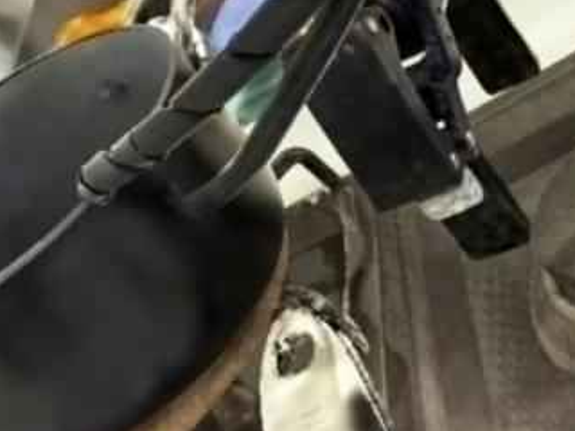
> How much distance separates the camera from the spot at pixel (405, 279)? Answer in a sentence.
From the lens, the spot at pixel (405, 279) is about 56.1 centimeters away.
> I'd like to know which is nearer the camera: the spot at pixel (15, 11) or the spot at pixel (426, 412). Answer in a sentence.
Measured from the camera, the closer of the spot at pixel (15, 11) and the spot at pixel (426, 412) is the spot at pixel (426, 412).
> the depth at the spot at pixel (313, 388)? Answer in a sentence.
The scene depth at the spot at pixel (313, 388) is 32.7 centimeters.
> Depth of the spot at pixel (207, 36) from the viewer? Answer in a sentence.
Looking through the camera, the spot at pixel (207, 36) is about 130.3 centimeters away.
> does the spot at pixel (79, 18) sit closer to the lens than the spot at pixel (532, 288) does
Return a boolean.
False
